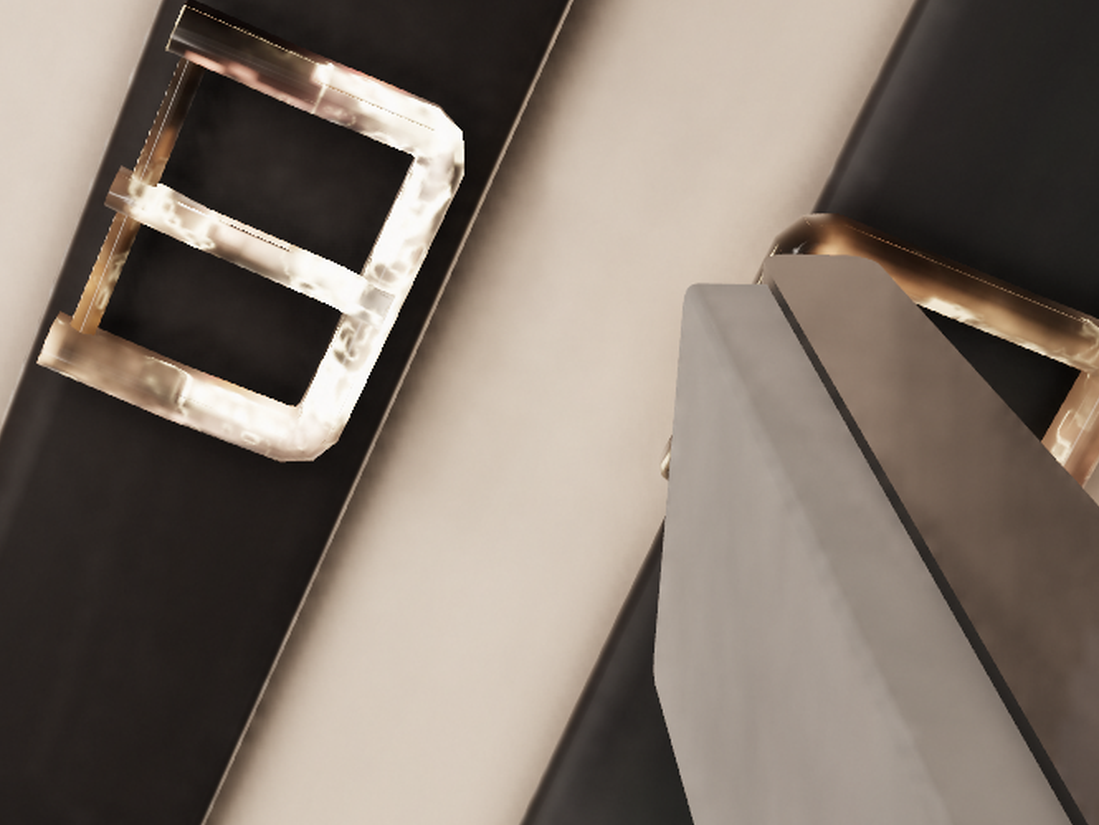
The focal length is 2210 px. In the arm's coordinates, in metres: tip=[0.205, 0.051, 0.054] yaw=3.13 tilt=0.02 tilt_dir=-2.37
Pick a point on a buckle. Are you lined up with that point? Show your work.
Buckle: at (377, 291)
Going straight down, the gripper lands at: (315, 169)
Offset right in the image ≈ 0.004 m
Offset up in the image ≈ -0.006 m
Image right, in the arm's axes = (cos(yaw), sin(yaw)) = (cos(3.13), sin(3.13)) = (-1.000, 0.012)
Image up, in the arm's axes = (-sin(yaw), cos(yaw)) = (-0.012, -1.000)
Move = offset right × image right + offset up × image up = 0.004 × (-1.000, 0.012) + (-0.006) × (-0.012, -1.000) = (-0.004, 0.006) m
Target = tip + move = (0.205, 0.051) + (-0.004, 0.006) = (0.201, 0.057) m
Length of the move = √((-0.004)² + 0.006²) = 0.007 m
Lined up (within 0.02 m)? 0.007 < 0.02, so yes
